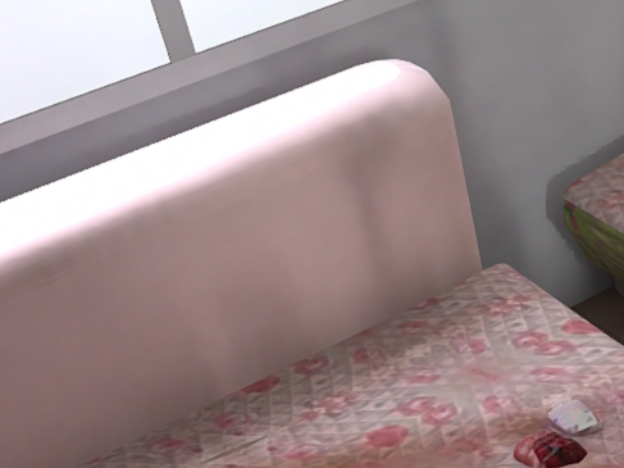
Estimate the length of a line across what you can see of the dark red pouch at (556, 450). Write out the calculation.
Real size ≈ 12.2 cm
Opposite edges: (513, 450), (586, 450)
Apparent size = 586 - 513 = 73 px
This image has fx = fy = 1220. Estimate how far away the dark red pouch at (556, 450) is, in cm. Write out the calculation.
Depth = focal length × real size / apparent size = 1220 × 12.2 / 73 = 203.9 cm
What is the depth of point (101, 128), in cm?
227.5
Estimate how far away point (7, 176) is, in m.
2.215
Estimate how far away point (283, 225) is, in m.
2.226
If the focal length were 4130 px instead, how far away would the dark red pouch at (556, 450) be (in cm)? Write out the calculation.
Depth = focal length × real size / apparent size = 4130 × 12.2 / 73 = 690.2 cm
